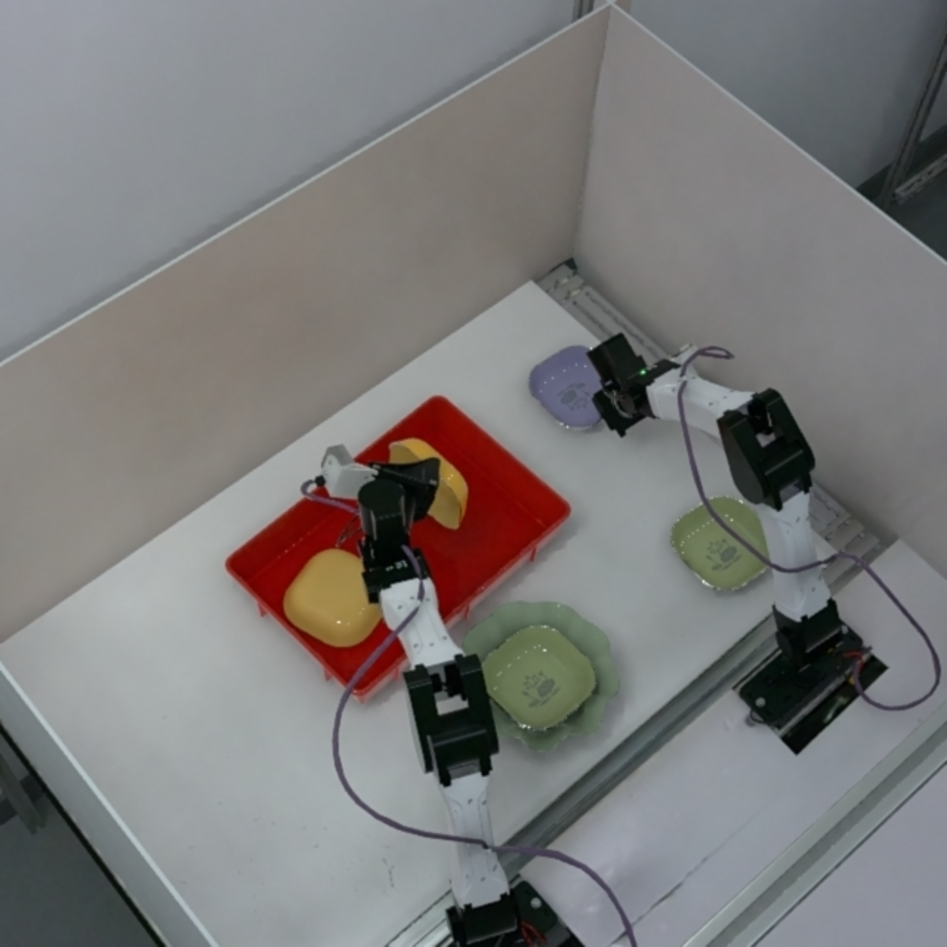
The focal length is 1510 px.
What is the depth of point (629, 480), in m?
2.348
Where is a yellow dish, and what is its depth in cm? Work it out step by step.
Pixel: (341, 594)
Edges: (300, 572), (375, 627)
Size in pixels = sqrt((375 - 300)^2 + (627 - 572)^2) = 93 px
True size: about 13.6 cm
Depth = focal length * true size / size in pixels = 1510 * 13.6 / 93 = 220.8 cm
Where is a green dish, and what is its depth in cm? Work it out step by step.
Pixel: (515, 669)
Edges: (504, 642), (573, 711)
Size in pixels = sqrt((573 - 504)^2 + (711 - 642)^2) = 98 px
True size: about 14.1 cm
Depth = focal length * true size / size in pixels = 1510 * 14.1 / 98 = 217.3 cm
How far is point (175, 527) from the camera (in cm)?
227.7
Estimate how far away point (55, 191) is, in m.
1.795
